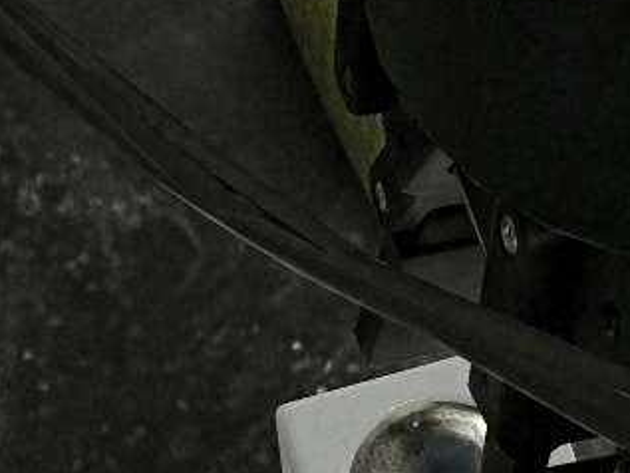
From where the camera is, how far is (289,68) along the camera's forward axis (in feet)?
2.13

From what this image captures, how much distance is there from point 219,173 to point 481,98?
3.4 centimetres

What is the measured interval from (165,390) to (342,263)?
0.35 meters

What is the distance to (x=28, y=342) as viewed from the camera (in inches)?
24.31

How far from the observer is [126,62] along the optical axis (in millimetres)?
653

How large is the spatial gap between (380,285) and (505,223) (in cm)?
7.4

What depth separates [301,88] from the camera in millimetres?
648

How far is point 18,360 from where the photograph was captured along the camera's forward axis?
0.61 m

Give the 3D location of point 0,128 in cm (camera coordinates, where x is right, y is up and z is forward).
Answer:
(-7.8, 2.7, 64.6)

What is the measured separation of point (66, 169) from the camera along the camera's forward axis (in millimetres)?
639

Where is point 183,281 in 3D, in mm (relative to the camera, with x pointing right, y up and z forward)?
(-31, -11, 624)

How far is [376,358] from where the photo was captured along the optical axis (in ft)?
1.42

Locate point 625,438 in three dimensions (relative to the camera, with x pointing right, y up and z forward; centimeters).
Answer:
(2.9, -1.9, 24.4)

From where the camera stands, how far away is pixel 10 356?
616mm

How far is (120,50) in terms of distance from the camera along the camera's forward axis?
655 millimetres
